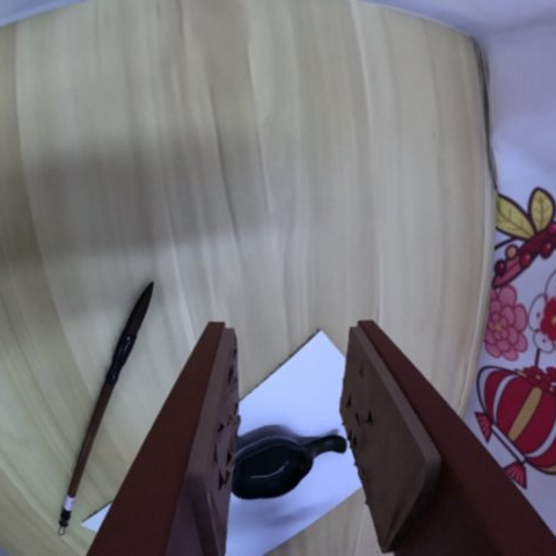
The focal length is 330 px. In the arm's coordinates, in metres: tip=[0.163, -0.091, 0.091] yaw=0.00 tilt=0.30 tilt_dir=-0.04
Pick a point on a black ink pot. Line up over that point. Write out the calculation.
Black ink pot: pixel (258, 478)
Spot straight below the gripper: (207, 252)
Offset right in the picture: about 0.026 m
Offset up in the picture: about -0.193 m
Picture right, in the arm's axes = (cos(yaw), sin(yaw)) = (cos(0.00), sin(0.00)) = (1.000, 0.000)
Picture up, in the arm's axes = (-sin(yaw), cos(yaw)) = (0.000, 1.000)
Move = offset right * picture right + offset up * picture up = 0.026 * (1.000, 0.000) + (-0.193) * (0.000, 1.000) = (0.026, -0.193) m
Target = tip + move = (0.163, -0.091) + (0.026, -0.193) = (0.189, -0.284) m
Length of the move = sqrt(0.026^2 + (-0.193)^2) = 0.195 m
Lined up before the move (within 0.02 m)? 0.195 >= 0.02, so no
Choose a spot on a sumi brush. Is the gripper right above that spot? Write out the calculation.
Sumi brush: pixel (125, 351)
Spot straight below the gripper: (207, 252)
Offset right in the picture: about -0.055 m
Offset up in the picture: about -0.053 m
Picture right, in the arm's axes = (cos(yaw), sin(yaw)) = (cos(0.00), sin(0.00)) = (1.000, 0.000)
Picture up, in the arm's axes = (-sin(yaw), cos(yaw)) = (0.000, 1.000)
Move = offset right * picture right + offset up * picture up = -0.055 * (1.000, 0.000) + (-0.053) * (0.000, 1.000) = (-0.055, -0.053) m
Target = tip + move = (0.163, -0.091) + (-0.055, -0.053) = (0.108, -0.144) m
Length of the move = sqrt((-0.055)^2 + (-0.053)^2) = 0.076 m
Lined up (within 0.02 m)? 0.076 >= 0.02, so no
